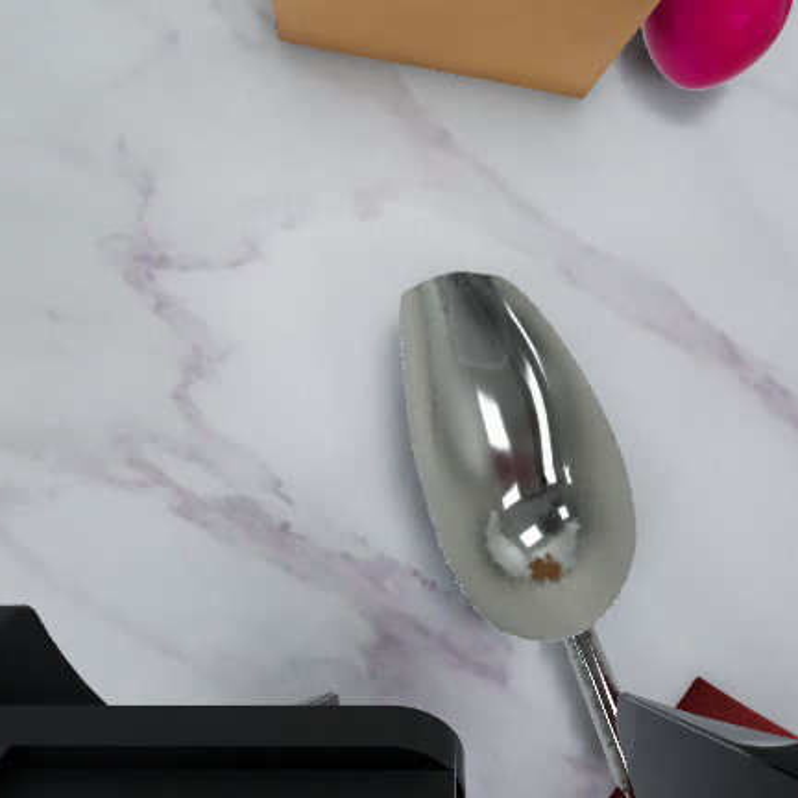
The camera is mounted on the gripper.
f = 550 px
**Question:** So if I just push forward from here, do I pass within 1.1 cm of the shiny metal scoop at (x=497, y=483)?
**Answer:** nope

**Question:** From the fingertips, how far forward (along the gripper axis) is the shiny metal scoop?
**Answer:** 15.9 cm

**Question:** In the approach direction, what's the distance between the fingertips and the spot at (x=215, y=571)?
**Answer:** 11.6 cm

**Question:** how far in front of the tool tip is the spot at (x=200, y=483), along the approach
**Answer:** 13.1 cm

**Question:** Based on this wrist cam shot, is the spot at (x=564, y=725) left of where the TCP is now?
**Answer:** nope

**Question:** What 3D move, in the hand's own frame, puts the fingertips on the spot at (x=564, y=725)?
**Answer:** 5.3 cm to the right, 15.7 cm down, 12.1 cm forward

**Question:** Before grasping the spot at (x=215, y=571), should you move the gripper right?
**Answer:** nope

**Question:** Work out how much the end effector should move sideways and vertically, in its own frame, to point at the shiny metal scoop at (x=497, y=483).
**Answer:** 1.4 cm to the right, 2.1 cm down

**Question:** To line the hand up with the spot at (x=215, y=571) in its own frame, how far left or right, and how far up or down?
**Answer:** 12.9 cm to the left, 5.0 cm down

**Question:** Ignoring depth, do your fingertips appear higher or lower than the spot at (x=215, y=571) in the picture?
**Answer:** lower

